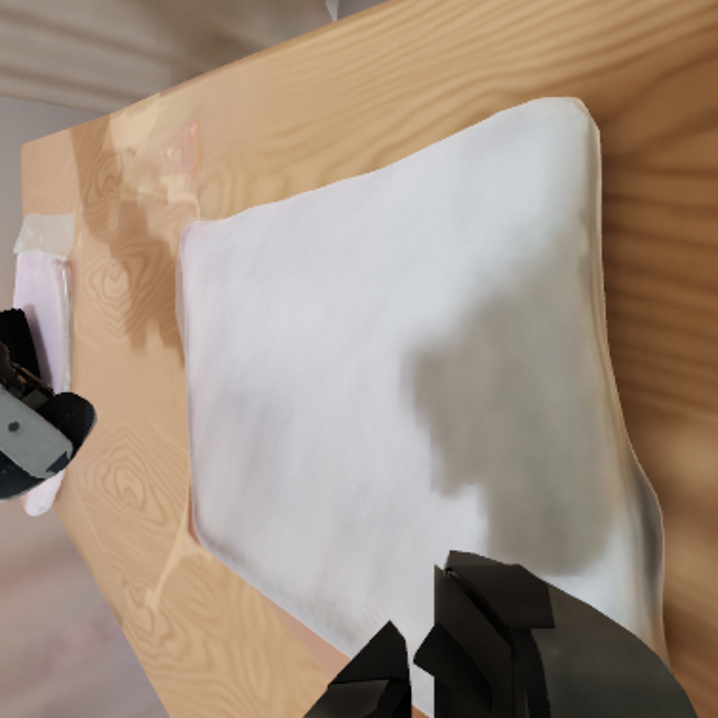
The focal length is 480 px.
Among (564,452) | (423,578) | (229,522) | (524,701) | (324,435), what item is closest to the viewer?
(524,701)

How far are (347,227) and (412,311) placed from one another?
0.157ft

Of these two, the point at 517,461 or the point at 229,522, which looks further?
the point at 229,522

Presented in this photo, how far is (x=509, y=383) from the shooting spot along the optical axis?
0.149m

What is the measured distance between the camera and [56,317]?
0.740m

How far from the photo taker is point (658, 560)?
0.162 m

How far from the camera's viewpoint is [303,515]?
0.735ft

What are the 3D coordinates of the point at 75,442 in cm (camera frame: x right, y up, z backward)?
(-15.1, -4.0, -28.0)

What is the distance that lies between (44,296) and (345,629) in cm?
74.6

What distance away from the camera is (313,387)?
0.206 metres

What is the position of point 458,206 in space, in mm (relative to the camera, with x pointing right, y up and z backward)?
(33, 51, -151)

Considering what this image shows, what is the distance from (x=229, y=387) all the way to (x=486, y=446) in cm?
15.1

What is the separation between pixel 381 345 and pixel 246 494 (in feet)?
0.422

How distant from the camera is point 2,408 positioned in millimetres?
257

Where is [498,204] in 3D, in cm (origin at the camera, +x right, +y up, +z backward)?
(4.4, 4.9, -14.3)

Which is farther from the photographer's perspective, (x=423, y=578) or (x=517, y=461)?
(x=423, y=578)

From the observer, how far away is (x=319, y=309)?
195mm

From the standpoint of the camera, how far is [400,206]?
168 mm

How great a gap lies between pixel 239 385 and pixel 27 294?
72.6 centimetres

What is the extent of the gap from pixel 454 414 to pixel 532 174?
0.260ft

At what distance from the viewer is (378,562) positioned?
0.196 m

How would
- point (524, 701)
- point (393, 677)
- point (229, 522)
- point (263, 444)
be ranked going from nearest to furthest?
point (524, 701)
point (393, 677)
point (263, 444)
point (229, 522)

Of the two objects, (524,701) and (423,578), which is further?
(423,578)
